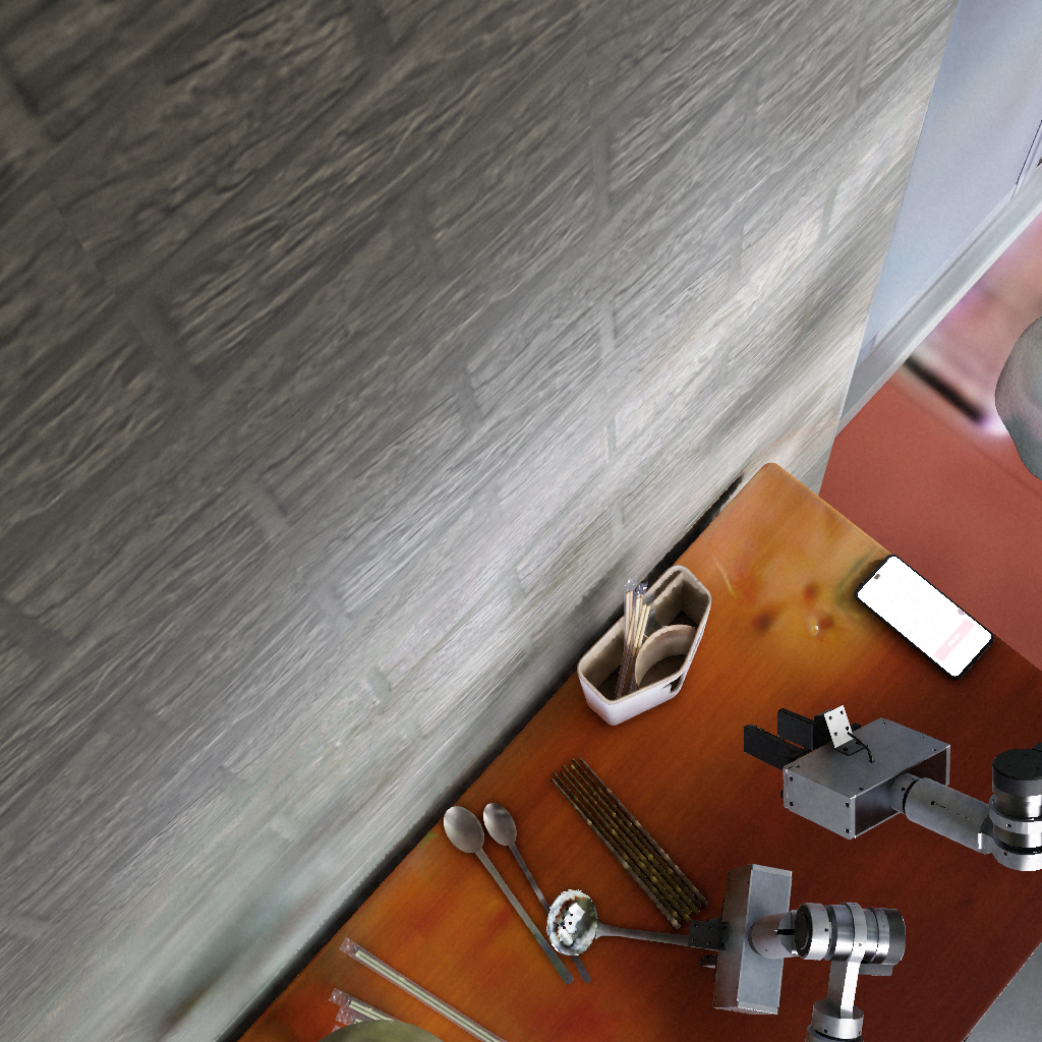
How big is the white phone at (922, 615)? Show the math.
True size ≈ 15.9 cm
Edge pixels: (871, 572), (976, 660)
Size in the image = √((976 - 871)² + (660 - 572)²) = 137 px
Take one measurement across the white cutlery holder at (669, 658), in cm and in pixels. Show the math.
True size ≈ 19.5 cm
Edge pixels: (594, 711), (710, 592)
Size in the image = √((710 - 594)² + (711 - 592)²) = 166 px
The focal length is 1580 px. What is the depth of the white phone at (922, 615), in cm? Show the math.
Depth = focal length × true size / size in the image = 1580 × 15.9 / 137 = 183.4 cm
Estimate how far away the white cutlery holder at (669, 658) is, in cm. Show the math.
Depth = focal length × true size / size in the image = 1580 × 19.5 / 166 = 185.6 cm
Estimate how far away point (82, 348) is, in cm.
72.1
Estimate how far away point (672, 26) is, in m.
0.980
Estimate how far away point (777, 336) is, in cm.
167.9
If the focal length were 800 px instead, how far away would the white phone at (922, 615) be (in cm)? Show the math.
Depth = focal length × true size / size in the image = 800 × 15.9 / 137 = 92.8 cm
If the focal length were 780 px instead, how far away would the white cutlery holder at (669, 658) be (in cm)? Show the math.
Depth = focal length × true size / size in the image = 780 × 19.5 / 166 = 91.6 cm
